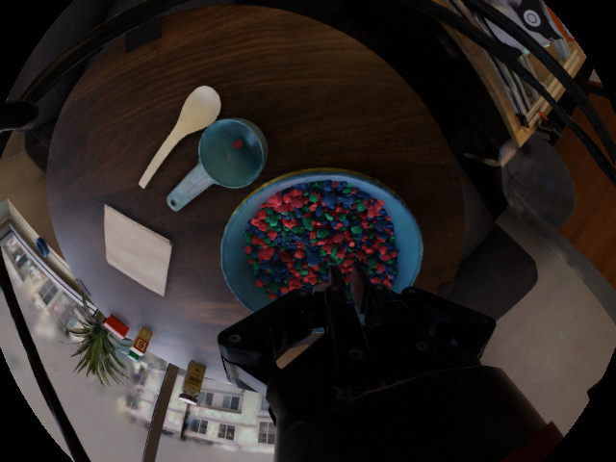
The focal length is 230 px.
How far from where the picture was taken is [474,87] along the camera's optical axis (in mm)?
939

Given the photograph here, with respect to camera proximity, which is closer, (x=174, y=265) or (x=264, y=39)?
(x=264, y=39)

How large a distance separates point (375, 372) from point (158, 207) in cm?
27.4

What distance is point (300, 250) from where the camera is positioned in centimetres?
21.1

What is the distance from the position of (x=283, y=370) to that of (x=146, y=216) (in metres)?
0.27

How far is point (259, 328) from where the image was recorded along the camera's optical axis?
0.281ft

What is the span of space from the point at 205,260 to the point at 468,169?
162.8 centimetres

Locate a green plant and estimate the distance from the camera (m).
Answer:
[100,337], 0.543 m

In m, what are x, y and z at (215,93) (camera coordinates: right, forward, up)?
(-0.082, 0.162, 0.120)

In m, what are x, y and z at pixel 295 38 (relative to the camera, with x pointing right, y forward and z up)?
(-0.010, 0.146, 0.167)

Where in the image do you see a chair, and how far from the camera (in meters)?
[526, 189], 0.698 meters

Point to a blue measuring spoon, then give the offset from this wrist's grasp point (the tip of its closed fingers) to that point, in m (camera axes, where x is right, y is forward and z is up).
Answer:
(224,173), offset (-0.105, 0.028, 0.088)

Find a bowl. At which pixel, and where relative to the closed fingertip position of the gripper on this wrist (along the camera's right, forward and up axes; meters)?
[407,253], offset (0.063, 0.023, 0.014)

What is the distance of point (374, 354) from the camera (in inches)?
2.87

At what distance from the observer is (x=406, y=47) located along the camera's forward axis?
575 millimetres

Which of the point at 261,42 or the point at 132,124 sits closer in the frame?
the point at 261,42

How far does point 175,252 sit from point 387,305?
0.27 m

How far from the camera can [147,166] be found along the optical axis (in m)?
0.20

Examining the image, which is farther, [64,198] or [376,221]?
[64,198]

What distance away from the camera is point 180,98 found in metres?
0.17

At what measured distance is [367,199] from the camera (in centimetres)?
18.0

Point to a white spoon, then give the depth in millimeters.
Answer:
(203, 104), 173 millimeters

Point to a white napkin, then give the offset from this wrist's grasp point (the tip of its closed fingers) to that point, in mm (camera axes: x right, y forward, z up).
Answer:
[151, 259], offset (-252, 101, -6)
